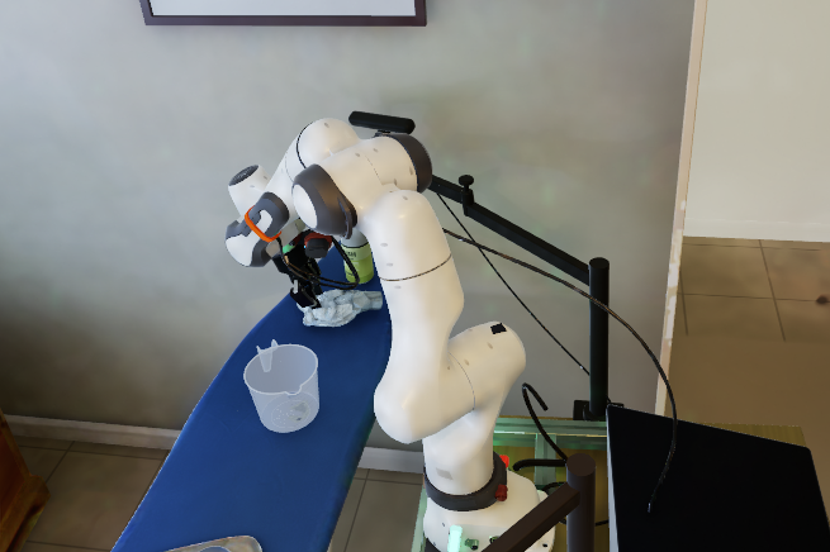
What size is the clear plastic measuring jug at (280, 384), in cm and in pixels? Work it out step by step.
True size ≈ 15.9 cm
Edges: (279, 345), (282, 432)
Size in pixels = √((282 − 279)² + (432 − 345)²) = 87 px
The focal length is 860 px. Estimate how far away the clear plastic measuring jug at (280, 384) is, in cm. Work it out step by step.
Distance from the camera = focal length × true size / size in pixels = 860 × 15.9 / 87 = 157.2 cm
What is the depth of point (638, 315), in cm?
216.8
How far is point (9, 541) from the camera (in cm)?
240.2
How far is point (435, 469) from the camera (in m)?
1.342
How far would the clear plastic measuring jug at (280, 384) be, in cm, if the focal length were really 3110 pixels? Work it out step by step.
Distance from the camera = focal length × true size / size in pixels = 3110 × 15.9 / 87 = 568.4 cm
